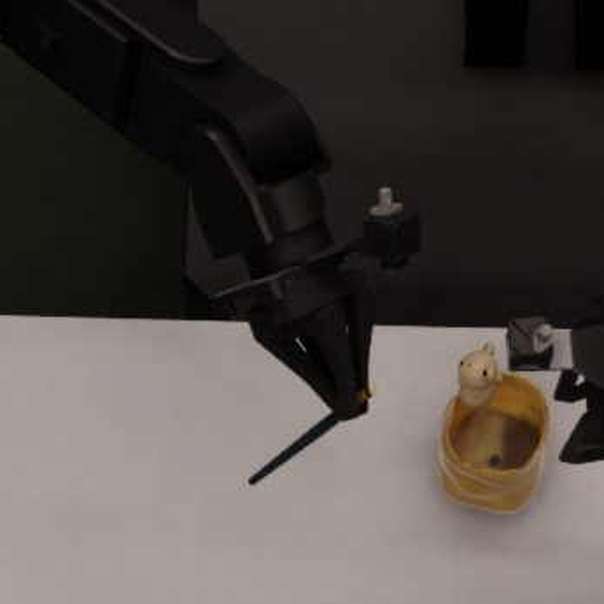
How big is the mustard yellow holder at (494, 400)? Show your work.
Real size ≈ 9.6 cm
Edge pixels: (483, 509), (502, 373)
Size in the image = √((502 − 483)² + (509 − 373)²) = 137 px
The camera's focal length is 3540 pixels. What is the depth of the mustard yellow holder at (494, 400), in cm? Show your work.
Depth = focal length × real size / size in the image = 3540 × 9.6 / 137 = 248.1 cm
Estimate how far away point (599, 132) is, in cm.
297.9
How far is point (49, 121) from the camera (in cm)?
327.6
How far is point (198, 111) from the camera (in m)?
2.132
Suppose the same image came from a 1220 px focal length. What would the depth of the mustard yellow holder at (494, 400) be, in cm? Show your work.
Depth = focal length × real size / size in the image = 1220 × 9.6 / 137 = 85.5 cm
